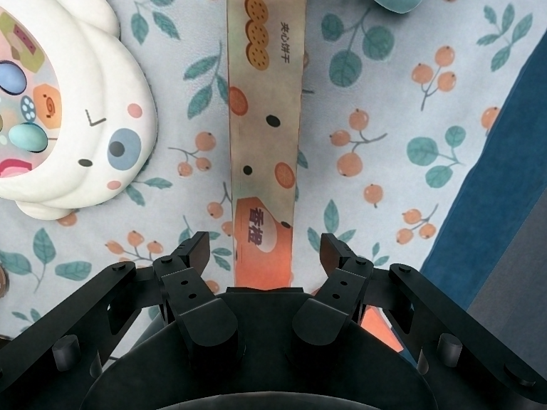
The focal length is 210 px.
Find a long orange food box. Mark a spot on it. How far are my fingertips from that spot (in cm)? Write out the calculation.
Where the fingertips would meet: at (265, 243), depth ≈ 15.0 cm
Long orange food box: at (258, 46), depth ≈ 13.3 cm
Ahead = object depth − fingertip depth = 13.3 − 15.0 = -1.7 cm
Right of the fingertips ≈ -0.4 cm
Down from the fingertips ≈ -13.0 cm
Straight-line distance = √(ahead² + right² + down²) = √((-1.7)² + (-0.4)² + (-13.0)²) = 13.1 cm
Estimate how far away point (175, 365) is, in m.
0.052
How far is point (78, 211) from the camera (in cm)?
23.8
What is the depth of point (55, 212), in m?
0.219
